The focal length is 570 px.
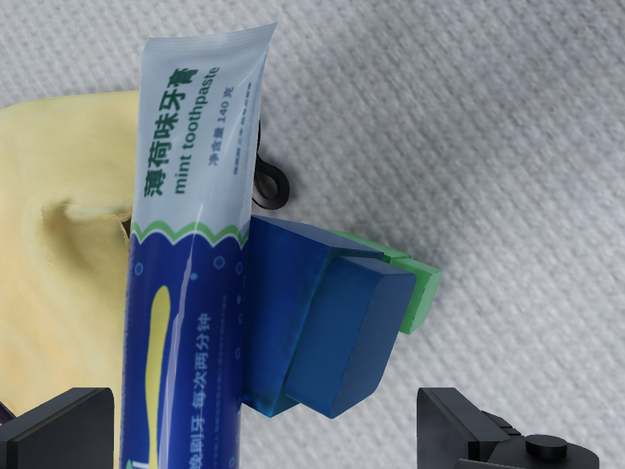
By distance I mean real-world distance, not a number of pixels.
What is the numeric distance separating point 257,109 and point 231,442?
10.7 centimetres

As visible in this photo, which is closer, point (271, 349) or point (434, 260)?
point (271, 349)

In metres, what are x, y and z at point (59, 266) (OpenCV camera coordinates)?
(-0.124, 0.016, 0.279)

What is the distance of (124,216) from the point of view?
315mm

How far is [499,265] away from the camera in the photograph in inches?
11.97

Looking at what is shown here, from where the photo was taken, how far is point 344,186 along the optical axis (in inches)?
12.74

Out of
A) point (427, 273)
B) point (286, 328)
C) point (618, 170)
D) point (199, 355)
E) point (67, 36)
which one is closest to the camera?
point (199, 355)

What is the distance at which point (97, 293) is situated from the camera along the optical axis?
28.9cm

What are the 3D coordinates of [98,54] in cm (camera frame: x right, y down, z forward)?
(-13.5, -11.4, 36.0)

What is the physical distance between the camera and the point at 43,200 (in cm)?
26.5

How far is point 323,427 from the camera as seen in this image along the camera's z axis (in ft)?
1.074

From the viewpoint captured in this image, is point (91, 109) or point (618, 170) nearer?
point (618, 170)

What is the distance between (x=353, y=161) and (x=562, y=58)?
0.394ft

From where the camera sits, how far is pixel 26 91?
14.71 inches

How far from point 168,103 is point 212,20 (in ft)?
0.584

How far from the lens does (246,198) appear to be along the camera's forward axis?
7.25 inches

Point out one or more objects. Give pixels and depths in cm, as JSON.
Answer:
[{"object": "toothpaste tube", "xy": [211, 115], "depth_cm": 17.9}]

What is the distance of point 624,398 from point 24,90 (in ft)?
1.311
